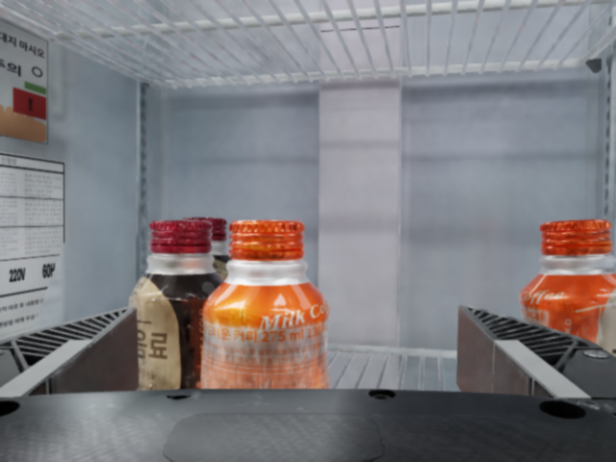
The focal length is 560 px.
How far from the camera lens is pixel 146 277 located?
328 mm

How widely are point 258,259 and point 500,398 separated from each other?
0.653 feet

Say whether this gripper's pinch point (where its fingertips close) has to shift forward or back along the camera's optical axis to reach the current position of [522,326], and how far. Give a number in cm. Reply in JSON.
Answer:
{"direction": "back", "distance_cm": 4.2}

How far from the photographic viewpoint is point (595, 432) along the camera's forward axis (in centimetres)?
6.1

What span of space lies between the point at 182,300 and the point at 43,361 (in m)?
0.193

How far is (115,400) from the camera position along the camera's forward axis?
0.069m

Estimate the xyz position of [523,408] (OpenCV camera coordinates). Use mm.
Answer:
(26, 21, 67)

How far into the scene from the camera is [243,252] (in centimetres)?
26.5

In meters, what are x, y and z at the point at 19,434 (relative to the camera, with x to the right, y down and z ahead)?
(-0.031, 0.022, 0.060)

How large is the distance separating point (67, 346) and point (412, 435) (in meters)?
0.101

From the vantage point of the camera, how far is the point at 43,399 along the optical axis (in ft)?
0.229

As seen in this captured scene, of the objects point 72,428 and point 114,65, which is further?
point 114,65

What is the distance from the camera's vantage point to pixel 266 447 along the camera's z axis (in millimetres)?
58

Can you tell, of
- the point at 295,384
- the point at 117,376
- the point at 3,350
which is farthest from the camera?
the point at 295,384

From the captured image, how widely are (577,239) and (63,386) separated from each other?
0.918 ft

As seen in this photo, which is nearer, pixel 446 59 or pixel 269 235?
pixel 269 235

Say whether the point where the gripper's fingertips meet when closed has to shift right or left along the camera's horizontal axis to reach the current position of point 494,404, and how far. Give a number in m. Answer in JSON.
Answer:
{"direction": "right", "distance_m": 0.026}

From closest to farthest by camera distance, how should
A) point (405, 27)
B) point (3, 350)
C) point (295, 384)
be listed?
point (3, 350), point (295, 384), point (405, 27)

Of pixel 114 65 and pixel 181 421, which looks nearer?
pixel 181 421

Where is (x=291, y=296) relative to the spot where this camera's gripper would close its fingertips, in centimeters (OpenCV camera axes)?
(-0.5, -0.3, 6.3)

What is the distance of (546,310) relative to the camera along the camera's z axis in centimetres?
30.6

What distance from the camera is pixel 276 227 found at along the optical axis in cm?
26.4

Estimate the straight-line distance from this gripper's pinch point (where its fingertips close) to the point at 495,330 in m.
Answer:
0.072

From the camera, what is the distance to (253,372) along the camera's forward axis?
0.823ft

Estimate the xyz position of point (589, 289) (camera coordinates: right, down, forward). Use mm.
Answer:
(151, 31, 299)

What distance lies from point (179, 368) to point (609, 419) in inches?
10.98
